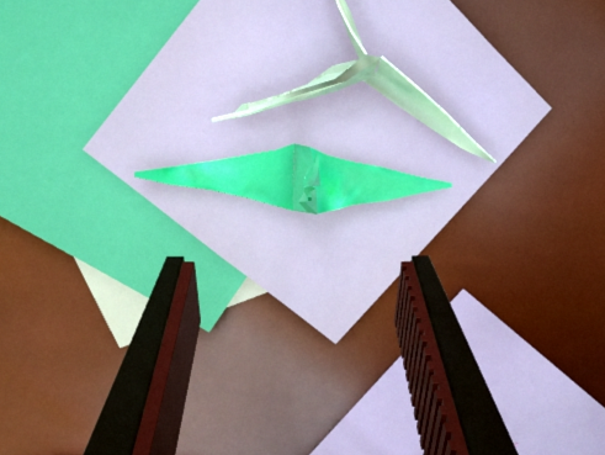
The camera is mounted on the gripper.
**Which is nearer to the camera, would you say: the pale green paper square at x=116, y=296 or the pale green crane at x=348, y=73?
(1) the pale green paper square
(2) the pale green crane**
2

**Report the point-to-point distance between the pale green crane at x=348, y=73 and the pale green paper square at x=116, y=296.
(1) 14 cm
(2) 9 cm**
1

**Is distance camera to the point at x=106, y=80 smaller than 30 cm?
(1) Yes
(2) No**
1

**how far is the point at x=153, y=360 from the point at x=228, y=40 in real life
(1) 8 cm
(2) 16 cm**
2

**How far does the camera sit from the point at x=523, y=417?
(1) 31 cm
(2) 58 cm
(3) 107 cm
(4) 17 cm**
1

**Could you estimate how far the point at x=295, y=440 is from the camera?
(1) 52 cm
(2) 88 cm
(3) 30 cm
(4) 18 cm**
3

